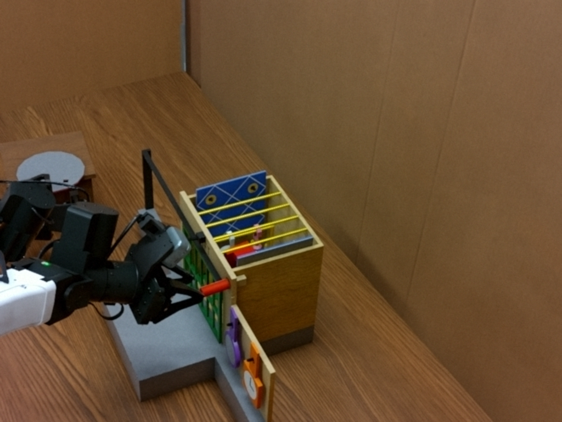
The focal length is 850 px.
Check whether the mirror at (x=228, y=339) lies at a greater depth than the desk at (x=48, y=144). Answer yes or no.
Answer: no
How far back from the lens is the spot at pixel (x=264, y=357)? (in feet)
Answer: 3.9 feet
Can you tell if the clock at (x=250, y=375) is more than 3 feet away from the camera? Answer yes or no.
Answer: yes
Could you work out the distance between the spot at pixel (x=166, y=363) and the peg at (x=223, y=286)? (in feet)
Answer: 0.6 feet
